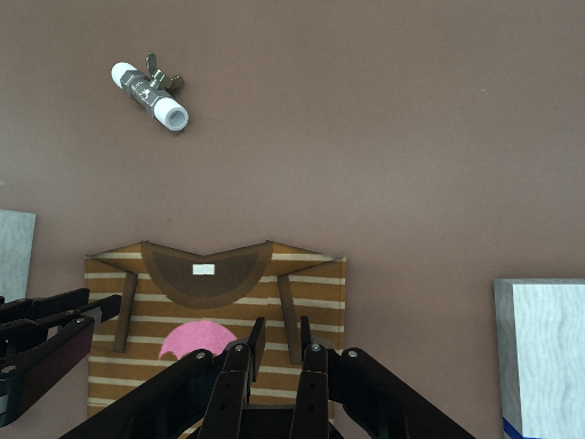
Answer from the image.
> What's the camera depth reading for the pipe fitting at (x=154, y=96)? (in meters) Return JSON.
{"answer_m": 0.219}
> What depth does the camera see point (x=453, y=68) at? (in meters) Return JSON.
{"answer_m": 0.216}
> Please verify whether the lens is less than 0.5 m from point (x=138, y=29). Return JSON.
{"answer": true}
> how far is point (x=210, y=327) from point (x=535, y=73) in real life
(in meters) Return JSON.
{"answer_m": 0.461}
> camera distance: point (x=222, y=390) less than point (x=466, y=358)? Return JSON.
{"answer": true}
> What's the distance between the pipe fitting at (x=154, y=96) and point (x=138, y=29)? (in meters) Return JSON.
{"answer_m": 0.138}
